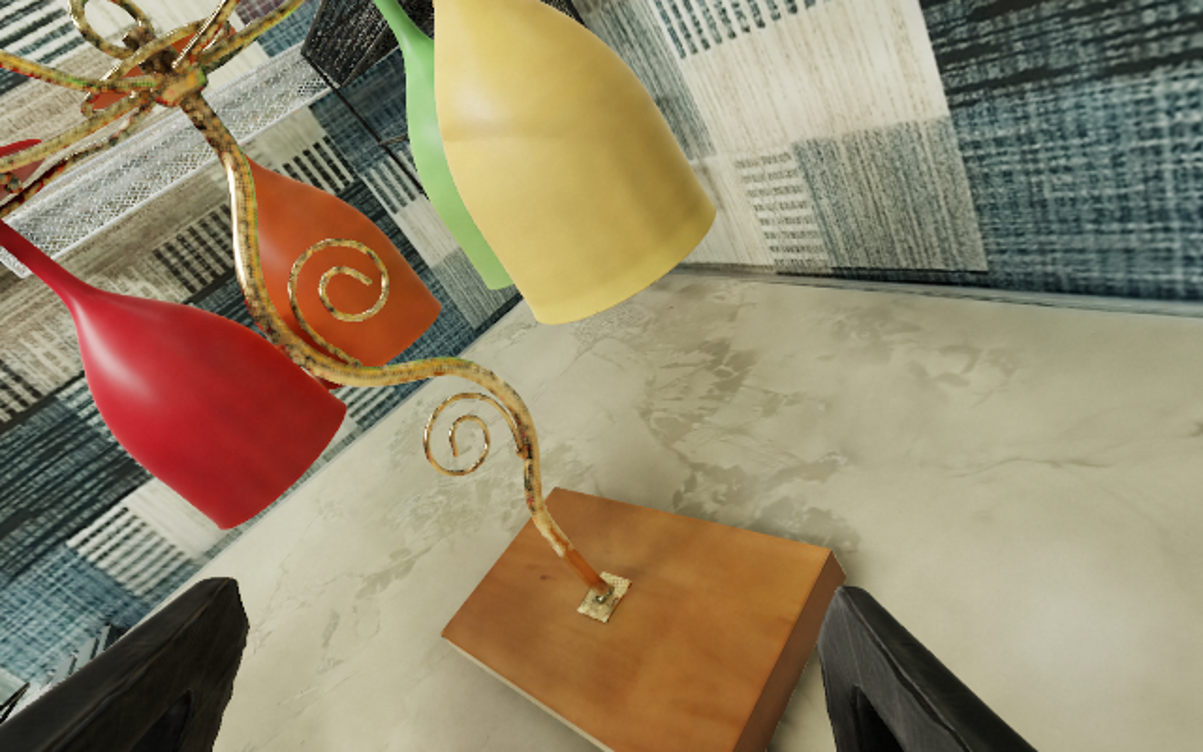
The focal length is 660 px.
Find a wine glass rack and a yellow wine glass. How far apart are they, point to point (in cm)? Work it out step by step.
Wine glass rack: at (728, 638), depth ≈ 29.0 cm
Yellow wine glass: at (589, 200), depth ≈ 21.1 cm
Difference in the image plane ≈ 18.2 cm
Depth difference = 29.0 − 21.1 = 7.9 cm
Straight-line distance = √(difference in the image plane² + depth difference²) = √(18.2² + 7.9²) = 19.8 cm
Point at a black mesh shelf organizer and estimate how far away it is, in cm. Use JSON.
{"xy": [324, 55], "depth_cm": 65.8}
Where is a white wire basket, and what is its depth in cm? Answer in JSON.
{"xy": [106, 155], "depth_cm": 63.2}
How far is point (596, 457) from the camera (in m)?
0.498
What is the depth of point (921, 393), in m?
0.370
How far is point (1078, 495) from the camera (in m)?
0.278
